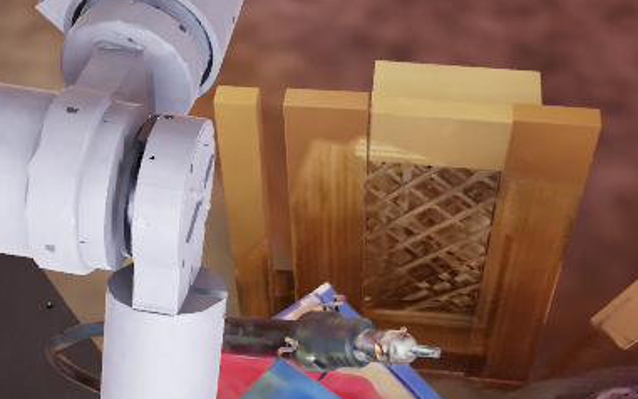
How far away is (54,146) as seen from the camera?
362mm

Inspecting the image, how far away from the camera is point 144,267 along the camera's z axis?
1.250 feet

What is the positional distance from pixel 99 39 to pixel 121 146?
0.07 meters

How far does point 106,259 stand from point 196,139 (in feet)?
0.18

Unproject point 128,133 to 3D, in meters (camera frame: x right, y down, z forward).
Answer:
(-0.072, -0.025, 0.380)

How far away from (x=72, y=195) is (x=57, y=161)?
1.3 centimetres

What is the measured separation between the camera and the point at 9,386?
130.1 cm

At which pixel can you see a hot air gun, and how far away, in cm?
(340, 336), 70.7 cm

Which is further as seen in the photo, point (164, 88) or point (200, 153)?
point (164, 88)

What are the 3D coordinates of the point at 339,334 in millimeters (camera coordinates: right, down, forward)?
(14, 95, 708)

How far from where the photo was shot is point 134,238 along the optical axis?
14.55 inches

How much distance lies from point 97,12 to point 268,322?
390 millimetres

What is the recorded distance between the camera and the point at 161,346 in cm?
39.3

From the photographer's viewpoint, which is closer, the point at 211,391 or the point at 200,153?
the point at 200,153

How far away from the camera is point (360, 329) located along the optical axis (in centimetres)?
71.1

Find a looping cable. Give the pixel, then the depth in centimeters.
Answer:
(94,329), 91.3 centimeters

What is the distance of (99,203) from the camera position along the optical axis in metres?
0.36

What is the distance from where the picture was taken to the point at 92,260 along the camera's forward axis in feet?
1.25

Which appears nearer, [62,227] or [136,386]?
[62,227]
